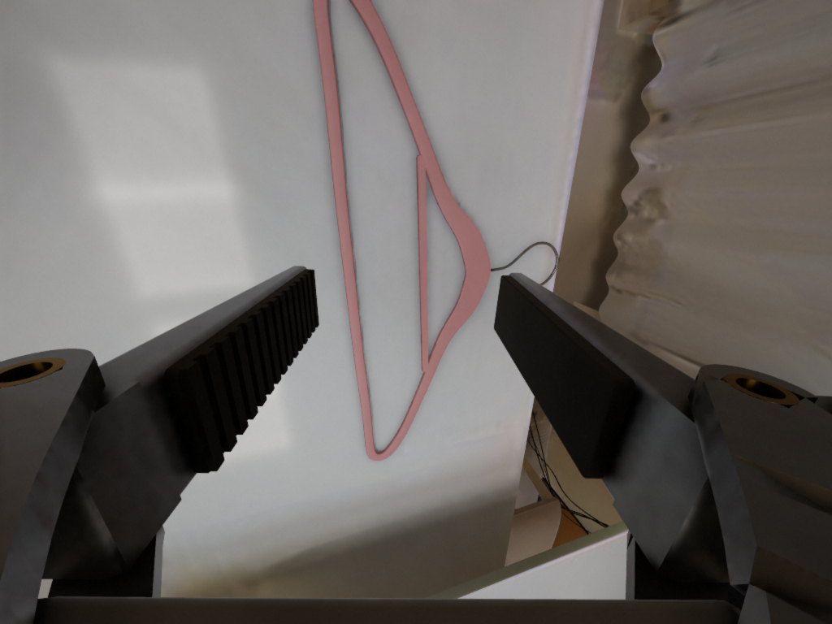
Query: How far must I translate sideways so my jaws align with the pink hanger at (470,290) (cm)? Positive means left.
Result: -5.8
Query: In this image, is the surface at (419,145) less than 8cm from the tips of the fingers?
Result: no
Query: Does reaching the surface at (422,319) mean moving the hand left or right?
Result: right
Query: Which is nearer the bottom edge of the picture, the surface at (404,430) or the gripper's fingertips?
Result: the surface at (404,430)
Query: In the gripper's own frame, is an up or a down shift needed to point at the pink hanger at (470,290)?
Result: down
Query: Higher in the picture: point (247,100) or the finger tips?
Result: point (247,100)
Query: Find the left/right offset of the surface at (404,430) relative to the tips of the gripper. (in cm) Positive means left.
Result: +0.8
